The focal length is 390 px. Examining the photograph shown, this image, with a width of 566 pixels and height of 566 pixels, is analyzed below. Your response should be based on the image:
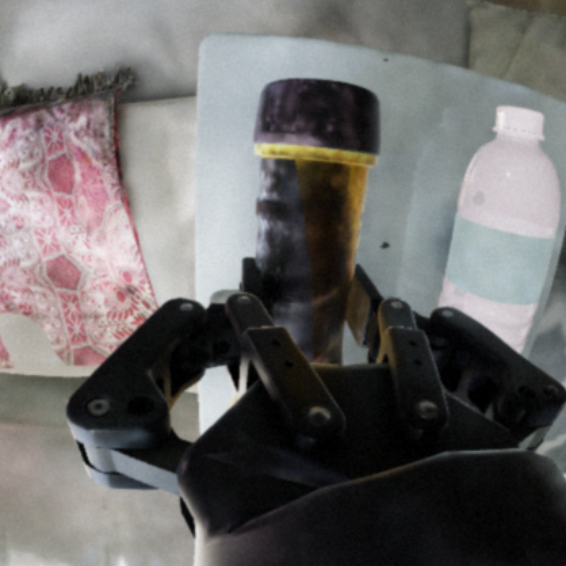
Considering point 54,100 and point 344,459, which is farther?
point 54,100

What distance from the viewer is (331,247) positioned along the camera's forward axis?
0.14m

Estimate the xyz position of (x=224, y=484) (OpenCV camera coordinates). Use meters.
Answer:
(-0.010, 0.038, 0.066)

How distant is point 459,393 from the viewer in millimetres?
123

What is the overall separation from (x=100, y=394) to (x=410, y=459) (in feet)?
0.23

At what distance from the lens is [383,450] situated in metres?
0.08

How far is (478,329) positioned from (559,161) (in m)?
0.19

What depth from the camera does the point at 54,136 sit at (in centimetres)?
35.1

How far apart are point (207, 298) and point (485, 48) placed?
46.8 centimetres

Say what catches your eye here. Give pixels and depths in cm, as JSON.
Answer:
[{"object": "red patterned fringed cloth", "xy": [49, 182], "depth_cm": 36.5}]

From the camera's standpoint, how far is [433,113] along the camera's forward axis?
0.20 m

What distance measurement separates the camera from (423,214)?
220mm

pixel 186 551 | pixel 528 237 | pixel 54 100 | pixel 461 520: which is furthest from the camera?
pixel 54 100

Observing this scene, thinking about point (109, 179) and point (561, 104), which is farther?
point (109, 179)

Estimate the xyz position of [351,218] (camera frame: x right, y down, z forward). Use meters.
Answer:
(0.026, -0.024, 0.143)

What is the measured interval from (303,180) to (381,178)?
0.298 feet

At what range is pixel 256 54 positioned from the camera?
0.572ft

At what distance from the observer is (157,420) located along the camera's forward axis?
77 millimetres
